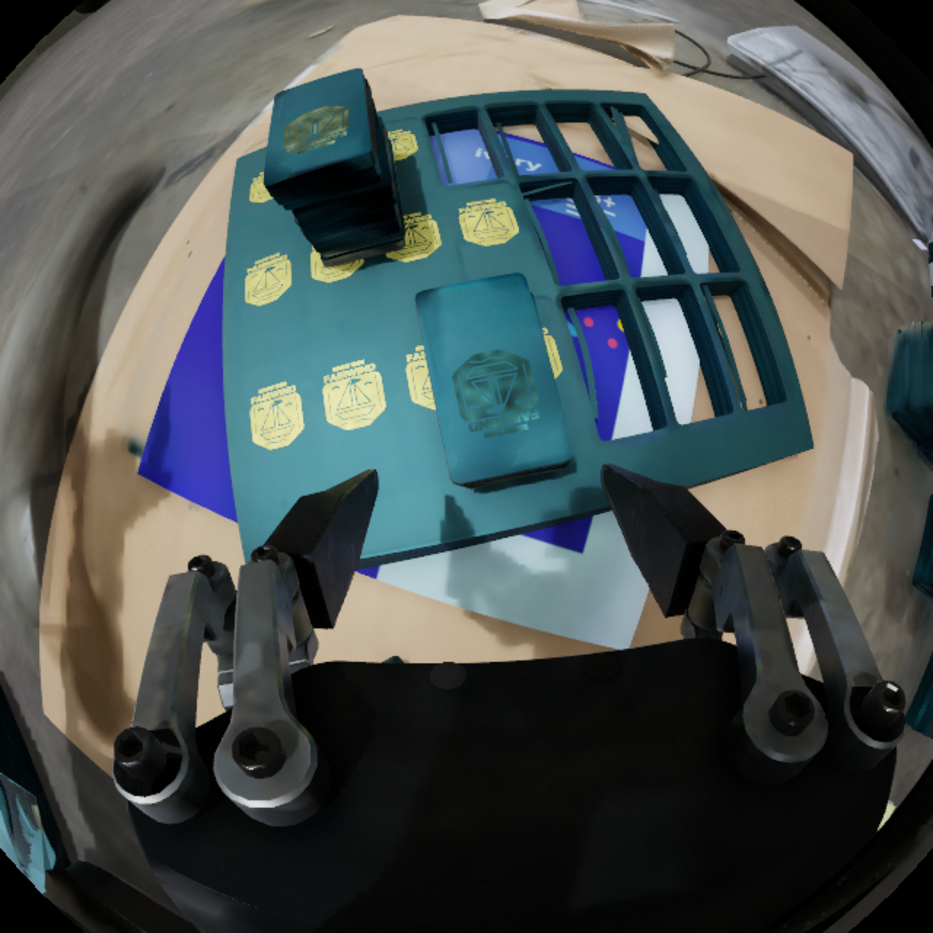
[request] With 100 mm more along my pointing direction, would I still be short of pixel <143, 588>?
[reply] No.
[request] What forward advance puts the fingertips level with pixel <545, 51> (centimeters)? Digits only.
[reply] 27.8
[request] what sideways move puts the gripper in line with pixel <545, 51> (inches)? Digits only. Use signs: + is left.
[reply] -2.8
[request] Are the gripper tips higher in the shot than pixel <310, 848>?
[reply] Yes.
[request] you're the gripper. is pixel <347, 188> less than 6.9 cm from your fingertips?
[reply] No.
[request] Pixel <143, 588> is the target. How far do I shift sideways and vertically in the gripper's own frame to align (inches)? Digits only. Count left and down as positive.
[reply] [9.6, 4.6]
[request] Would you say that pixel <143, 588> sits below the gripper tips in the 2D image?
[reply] Yes.
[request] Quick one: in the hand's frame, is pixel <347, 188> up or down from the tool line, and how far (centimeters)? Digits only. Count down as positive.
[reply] -11.4
